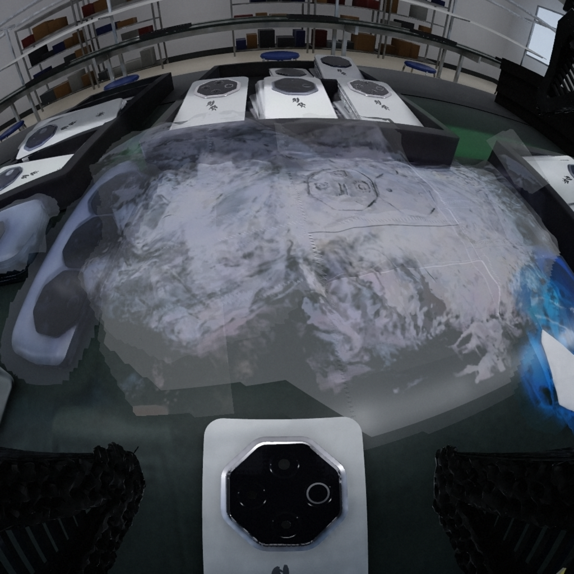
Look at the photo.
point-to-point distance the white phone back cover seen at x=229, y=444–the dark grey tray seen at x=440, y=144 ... 29 cm
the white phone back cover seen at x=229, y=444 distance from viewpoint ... 12 cm
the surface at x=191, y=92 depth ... 28 cm
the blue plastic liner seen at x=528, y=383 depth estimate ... 13 cm
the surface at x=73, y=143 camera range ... 26 cm
